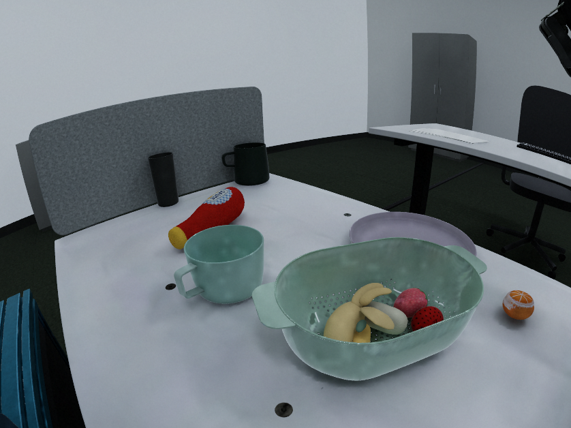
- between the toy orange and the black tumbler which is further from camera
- the black tumbler
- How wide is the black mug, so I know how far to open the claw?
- 4.9 inches
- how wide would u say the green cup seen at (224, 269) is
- 4.5 inches
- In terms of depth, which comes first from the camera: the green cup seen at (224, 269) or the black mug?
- the green cup
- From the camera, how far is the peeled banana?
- 14.0 inches
